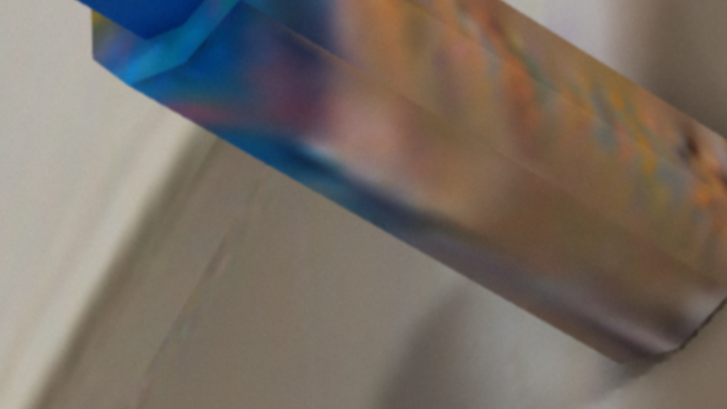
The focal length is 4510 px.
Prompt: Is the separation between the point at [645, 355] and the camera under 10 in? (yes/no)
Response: no

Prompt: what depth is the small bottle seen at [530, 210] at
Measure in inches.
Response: 22.2

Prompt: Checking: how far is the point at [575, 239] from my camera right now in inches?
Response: 22.4

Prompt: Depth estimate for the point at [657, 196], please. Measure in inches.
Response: 22.5

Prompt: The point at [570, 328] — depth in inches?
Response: 23.0

